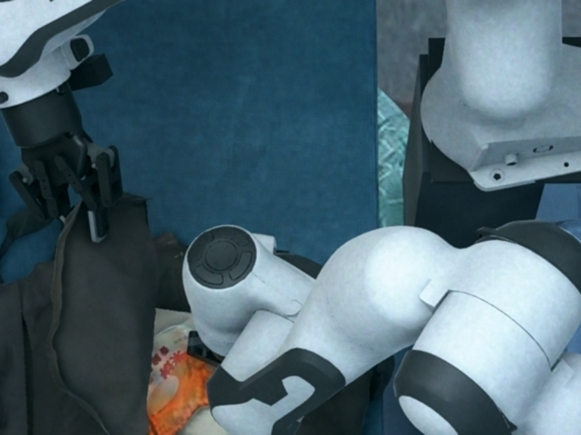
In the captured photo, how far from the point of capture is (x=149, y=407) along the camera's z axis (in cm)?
335.5

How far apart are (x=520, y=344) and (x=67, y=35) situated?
62.7 centimetres

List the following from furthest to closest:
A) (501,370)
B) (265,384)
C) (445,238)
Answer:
(445,238) → (265,384) → (501,370)

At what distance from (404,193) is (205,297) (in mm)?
863

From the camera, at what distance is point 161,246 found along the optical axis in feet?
11.26

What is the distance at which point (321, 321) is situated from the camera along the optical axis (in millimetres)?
2852

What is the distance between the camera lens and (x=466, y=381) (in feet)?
8.75

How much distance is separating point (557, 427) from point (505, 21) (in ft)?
1.65

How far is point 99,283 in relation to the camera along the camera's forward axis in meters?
3.21

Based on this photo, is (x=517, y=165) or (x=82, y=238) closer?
(x=82, y=238)

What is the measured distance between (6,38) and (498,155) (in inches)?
26.74

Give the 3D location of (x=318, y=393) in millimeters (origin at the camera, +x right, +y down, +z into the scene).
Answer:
(26, 163, 2906)

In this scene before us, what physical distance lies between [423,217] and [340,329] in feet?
2.68

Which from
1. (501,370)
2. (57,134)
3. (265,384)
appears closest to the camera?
(501,370)

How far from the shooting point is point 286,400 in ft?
9.68

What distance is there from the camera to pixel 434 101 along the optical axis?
3.44 m

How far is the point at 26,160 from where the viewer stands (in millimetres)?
3209

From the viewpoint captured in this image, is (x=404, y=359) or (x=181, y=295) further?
(x=181, y=295)

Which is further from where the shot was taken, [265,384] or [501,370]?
[265,384]

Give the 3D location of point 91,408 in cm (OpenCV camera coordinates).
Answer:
(-20.2, 19.4, 318.2)

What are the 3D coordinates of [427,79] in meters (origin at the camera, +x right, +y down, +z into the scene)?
(0.153, -0.155, 3.514)

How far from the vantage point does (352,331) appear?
2.81 m

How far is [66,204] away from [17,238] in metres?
0.23
